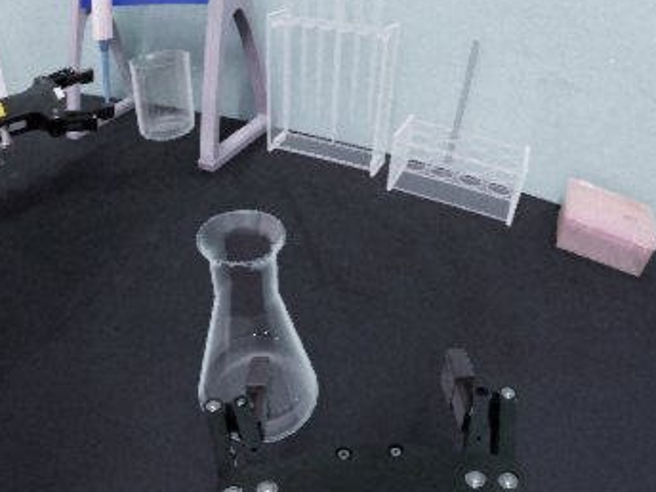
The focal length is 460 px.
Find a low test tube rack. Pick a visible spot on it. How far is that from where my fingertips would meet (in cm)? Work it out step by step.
Where the fingertips would meet: pixel (358, 372), depth: about 18.1 cm
Low test tube rack: pixel (462, 193), depth: about 54.3 cm
Forward = object depth - fingertip depth = 54.3 - 18.1 = 36.2 cm
Right of the fingertips: about 15.1 cm
Down from the fingertips: about -13.0 cm
Distance = sqrt(forward^2 + right^2 + down^2) = sqrt(36.2^2 + 15.1^2 + (-13.0)^2) = 41.3 cm
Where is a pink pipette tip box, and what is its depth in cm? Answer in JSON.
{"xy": [609, 220], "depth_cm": 43.5}
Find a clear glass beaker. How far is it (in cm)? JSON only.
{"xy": [170, 86], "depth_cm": 58.3}
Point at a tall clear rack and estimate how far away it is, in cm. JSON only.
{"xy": [327, 151], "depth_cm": 59.6}
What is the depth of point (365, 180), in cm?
56.6
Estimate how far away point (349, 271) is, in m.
0.435
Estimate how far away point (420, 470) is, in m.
0.123
